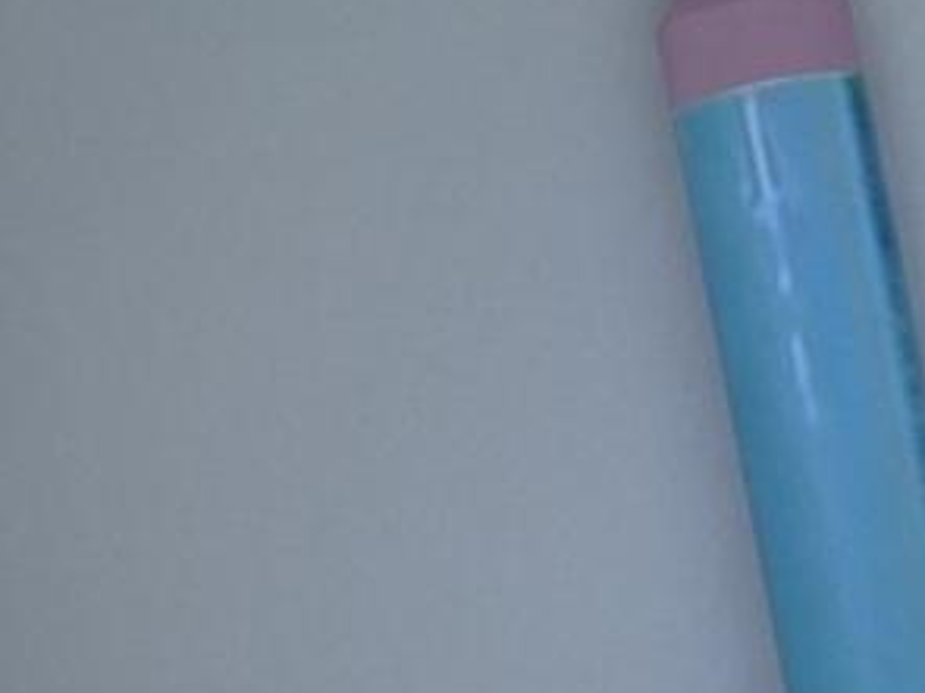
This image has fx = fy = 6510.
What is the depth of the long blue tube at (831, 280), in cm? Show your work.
True span ≈ 3.2 cm
Opposite edges: (709, 305), (902, 266)
Span in pixels = sqrt((902 - 709)^2 + (305 - 266)^2) = 197 px
Depth = focal length * true span / span in pixels = 6510 * 3.2 / 197 = 105.7 cm
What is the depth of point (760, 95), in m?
1.052
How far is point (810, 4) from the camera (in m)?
1.058
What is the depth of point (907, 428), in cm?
104.7
